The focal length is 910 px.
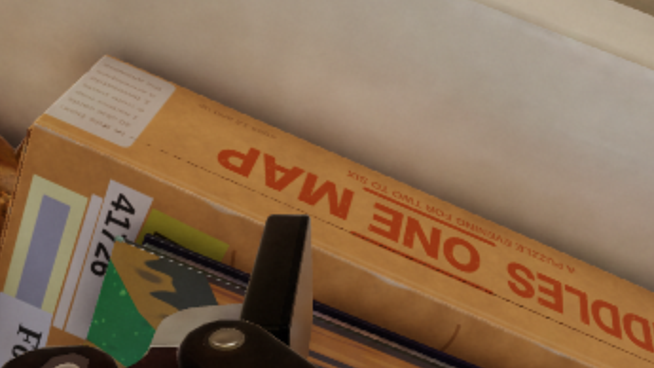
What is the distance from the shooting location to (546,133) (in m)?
0.28

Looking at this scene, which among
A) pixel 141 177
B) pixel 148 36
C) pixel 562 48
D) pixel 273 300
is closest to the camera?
pixel 273 300

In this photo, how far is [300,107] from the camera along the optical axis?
0.958ft

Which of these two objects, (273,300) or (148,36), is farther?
(148,36)

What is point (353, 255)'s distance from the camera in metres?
0.25

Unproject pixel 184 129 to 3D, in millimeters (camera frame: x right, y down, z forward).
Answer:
(-42, -16, 273)

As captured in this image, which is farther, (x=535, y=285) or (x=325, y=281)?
(x=535, y=285)

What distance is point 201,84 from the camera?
11.57 inches

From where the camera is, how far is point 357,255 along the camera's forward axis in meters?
0.25

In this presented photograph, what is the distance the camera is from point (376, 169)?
298 mm

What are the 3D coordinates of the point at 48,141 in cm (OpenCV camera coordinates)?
(-7.5, -1.1, 24.9)

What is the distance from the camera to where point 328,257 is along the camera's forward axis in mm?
250

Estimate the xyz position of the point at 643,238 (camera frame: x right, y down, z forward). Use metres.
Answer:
(0.103, 0.018, 0.293)

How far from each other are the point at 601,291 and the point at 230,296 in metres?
0.12

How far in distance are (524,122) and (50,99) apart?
0.15 meters

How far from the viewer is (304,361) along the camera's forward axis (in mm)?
107

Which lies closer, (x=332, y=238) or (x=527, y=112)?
(x=332, y=238)

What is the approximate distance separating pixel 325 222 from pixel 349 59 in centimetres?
5.4

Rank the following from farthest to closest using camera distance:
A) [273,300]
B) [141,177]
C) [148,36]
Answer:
[148,36] → [141,177] → [273,300]

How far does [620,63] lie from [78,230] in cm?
16.6

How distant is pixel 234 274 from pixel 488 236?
3.33 inches

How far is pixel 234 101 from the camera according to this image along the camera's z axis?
295 millimetres

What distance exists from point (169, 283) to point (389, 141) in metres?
0.09
